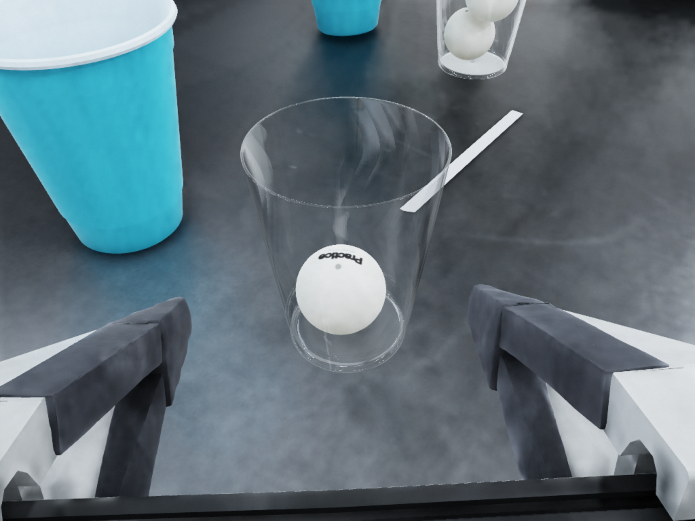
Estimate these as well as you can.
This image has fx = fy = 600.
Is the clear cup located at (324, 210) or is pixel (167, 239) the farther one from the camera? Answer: pixel (167, 239)
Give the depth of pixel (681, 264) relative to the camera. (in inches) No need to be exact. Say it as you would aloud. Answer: twelve inches
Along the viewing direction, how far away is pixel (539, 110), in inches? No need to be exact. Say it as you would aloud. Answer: seventeen inches
